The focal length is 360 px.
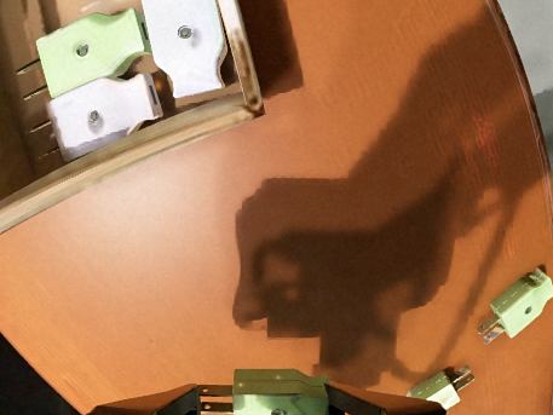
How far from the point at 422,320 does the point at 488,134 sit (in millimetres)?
117

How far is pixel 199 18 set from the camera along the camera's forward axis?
4.72 inches

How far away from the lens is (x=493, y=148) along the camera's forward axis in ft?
0.573

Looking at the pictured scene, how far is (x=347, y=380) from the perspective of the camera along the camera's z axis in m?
0.219

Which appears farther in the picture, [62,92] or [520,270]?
[520,270]

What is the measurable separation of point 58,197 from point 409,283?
0.182m

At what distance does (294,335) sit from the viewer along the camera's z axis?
0.203 m

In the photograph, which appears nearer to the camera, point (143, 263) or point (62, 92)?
point (62, 92)

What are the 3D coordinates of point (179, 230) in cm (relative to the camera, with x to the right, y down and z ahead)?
(-4.9, 1.1, 17.8)

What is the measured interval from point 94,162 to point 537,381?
1.210ft

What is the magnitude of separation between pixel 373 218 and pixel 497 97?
98 millimetres

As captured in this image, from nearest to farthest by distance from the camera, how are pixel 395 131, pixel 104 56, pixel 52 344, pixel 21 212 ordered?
pixel 21 212
pixel 104 56
pixel 395 131
pixel 52 344

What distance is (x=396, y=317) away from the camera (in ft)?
0.671

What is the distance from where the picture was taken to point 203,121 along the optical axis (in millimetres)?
102

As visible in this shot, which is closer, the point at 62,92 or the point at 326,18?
the point at 62,92

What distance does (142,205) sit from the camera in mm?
172

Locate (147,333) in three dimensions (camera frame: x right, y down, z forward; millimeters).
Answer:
(-77, 74, 197)

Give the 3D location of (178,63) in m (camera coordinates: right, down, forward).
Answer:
(-0.035, -0.055, 0.125)

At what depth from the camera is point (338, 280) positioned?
193 millimetres

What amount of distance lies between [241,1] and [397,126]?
0.306 ft

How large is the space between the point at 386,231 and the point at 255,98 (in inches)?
4.37

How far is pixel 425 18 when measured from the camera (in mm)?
152

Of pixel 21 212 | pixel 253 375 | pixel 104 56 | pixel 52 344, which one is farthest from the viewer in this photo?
pixel 52 344
